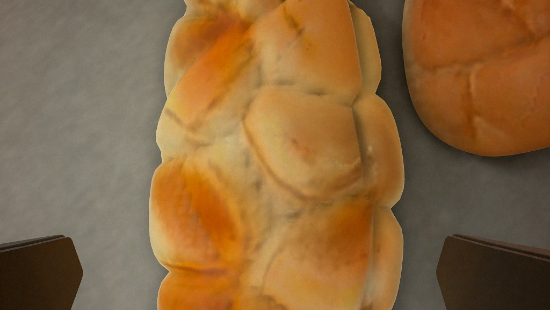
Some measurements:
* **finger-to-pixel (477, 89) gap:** 3.4 inches
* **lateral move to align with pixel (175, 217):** 1.0 inches to the left
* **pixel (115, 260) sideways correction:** 2.0 inches to the left
